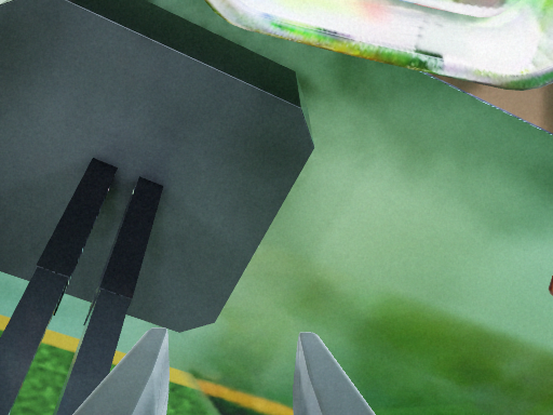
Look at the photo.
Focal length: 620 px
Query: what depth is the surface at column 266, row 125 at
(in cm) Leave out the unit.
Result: 116.3
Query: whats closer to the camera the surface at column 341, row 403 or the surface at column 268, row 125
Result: surface at column 341, row 403
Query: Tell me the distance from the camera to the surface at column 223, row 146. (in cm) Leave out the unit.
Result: 118.2
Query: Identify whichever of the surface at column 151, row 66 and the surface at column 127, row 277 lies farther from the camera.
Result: surface at column 151, row 66
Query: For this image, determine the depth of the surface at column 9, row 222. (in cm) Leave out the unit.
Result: 125.6
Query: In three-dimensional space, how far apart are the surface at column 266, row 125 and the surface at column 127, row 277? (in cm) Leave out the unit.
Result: 39.3
